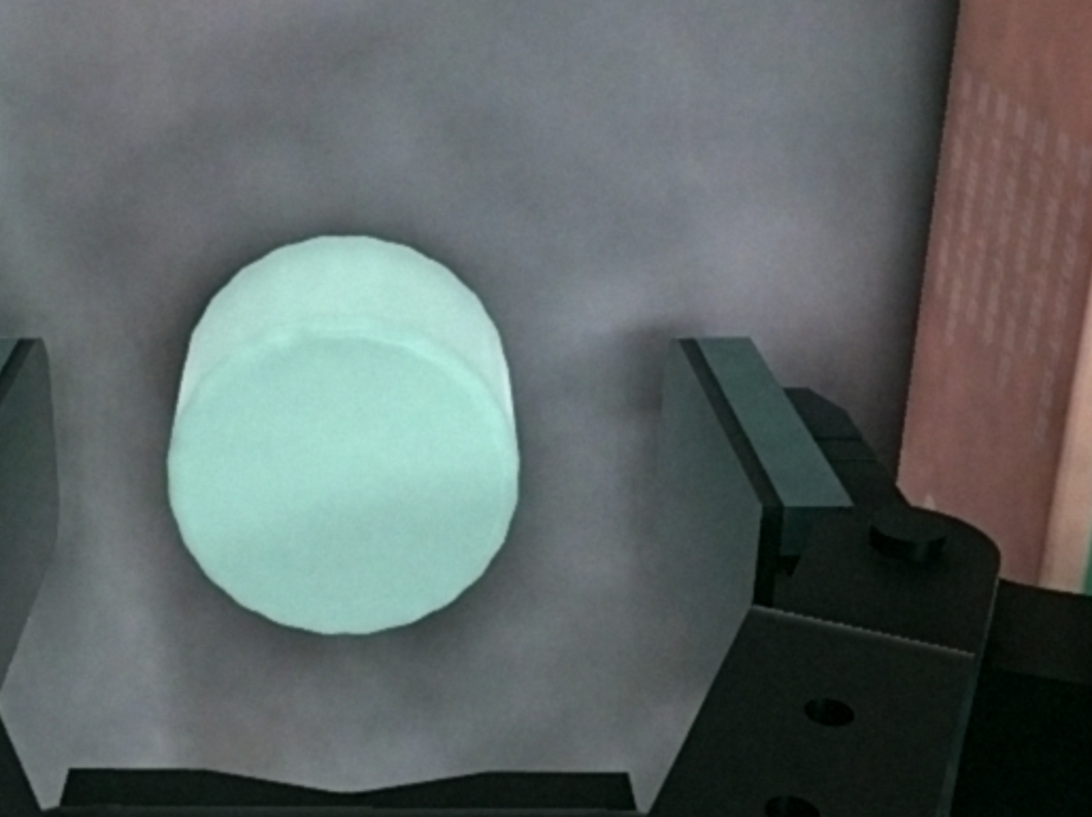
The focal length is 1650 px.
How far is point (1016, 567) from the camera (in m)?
0.14
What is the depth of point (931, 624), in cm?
10.1
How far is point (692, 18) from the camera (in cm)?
15.2
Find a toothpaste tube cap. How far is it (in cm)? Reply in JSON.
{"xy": [365, 413], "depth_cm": 14.3}
